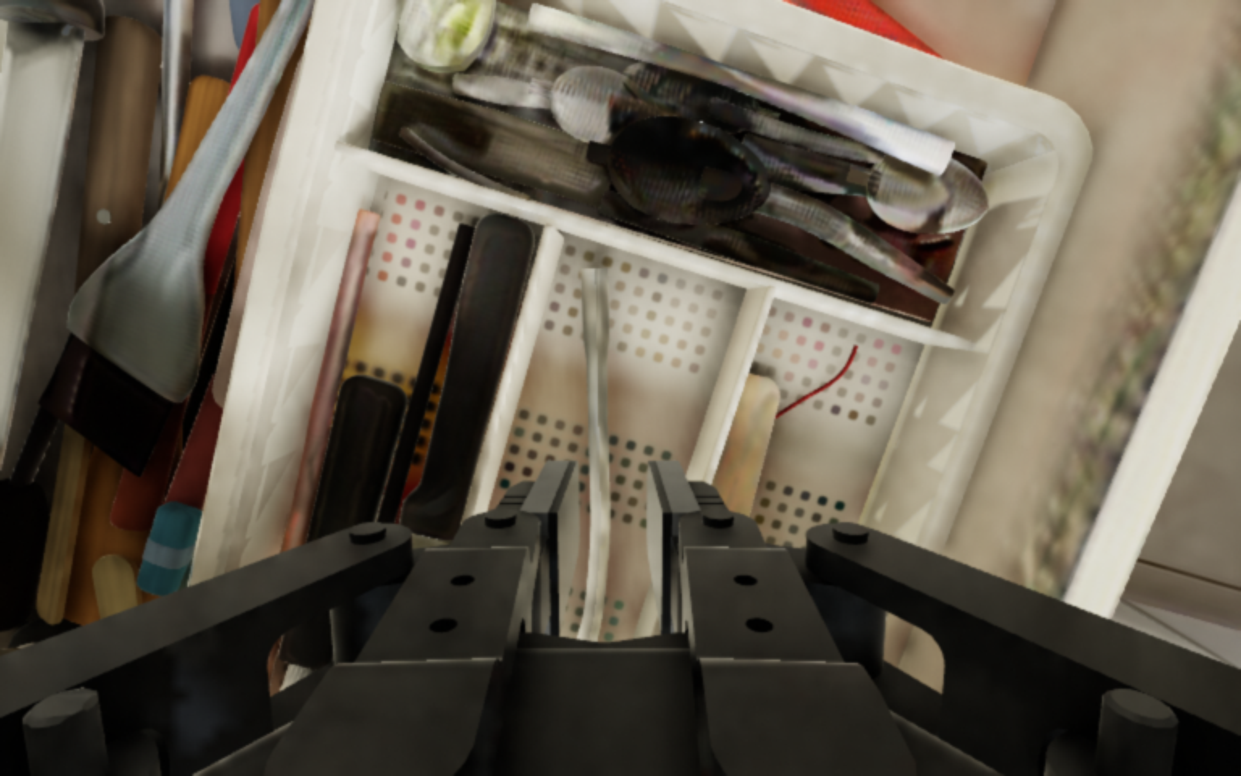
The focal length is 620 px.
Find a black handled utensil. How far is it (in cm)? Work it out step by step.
Pixel: (361, 480)
Opposite edges: (324, 456), (389, 470)
Apparent size = sqrt((389 - 324)**2 + (470 - 456)**2) = 66 px
True size ~ 2.1 cm
Depth = focal length * true size / apparent size = 620 * 2.1 / 66 = 19.7 cm
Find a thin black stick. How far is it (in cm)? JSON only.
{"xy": [429, 351], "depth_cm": 19.2}
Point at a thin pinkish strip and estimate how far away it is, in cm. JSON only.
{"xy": [330, 383], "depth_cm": 19.3}
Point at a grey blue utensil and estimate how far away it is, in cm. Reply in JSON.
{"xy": [154, 359], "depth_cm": 18.5}
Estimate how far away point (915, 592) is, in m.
0.074
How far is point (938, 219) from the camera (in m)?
0.181
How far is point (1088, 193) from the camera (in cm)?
15.7
